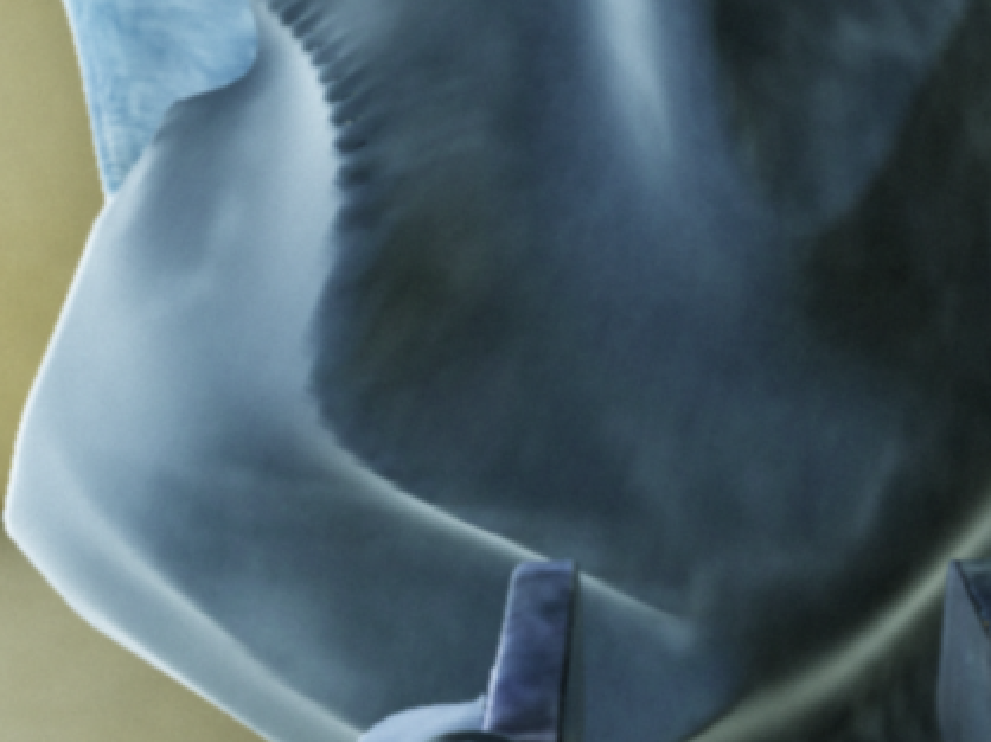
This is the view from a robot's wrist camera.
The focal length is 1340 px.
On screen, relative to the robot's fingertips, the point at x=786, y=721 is lower.
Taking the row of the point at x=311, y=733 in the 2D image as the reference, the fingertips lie above it.
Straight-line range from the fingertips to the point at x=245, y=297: 9.3 centimetres.
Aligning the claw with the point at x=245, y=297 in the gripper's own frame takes 7.2 centimetres left and 2.5 centimetres up.
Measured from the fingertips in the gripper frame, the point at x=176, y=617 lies 8.8 centimetres left, 2.7 centimetres down and 5.1 centimetres forward.
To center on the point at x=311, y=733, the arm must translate left.
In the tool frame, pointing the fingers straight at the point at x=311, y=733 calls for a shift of 6.6 centimetres left and 4.1 centimetres down.
